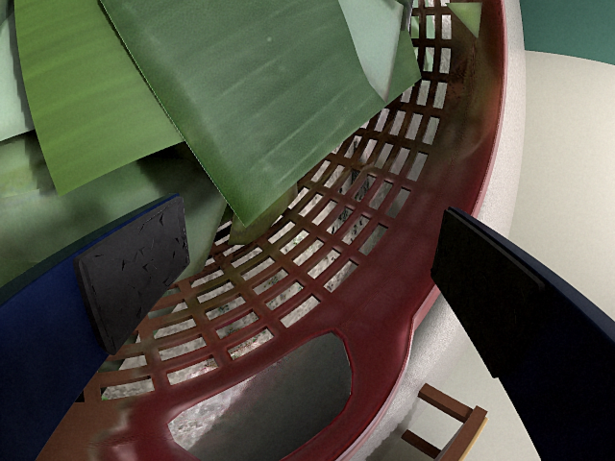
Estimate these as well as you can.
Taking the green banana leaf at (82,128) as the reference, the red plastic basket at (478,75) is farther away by 9 centimetres.
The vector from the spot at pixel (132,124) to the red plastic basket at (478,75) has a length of 23 centimetres.
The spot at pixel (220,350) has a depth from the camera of 12 centimetres.
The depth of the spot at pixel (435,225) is 16 centimetres.
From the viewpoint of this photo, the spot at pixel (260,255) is 18 centimetres away.
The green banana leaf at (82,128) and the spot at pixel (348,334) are 15 centimetres apart.
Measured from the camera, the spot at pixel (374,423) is 10 centimetres away.
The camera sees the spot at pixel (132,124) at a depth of 9 centimetres.
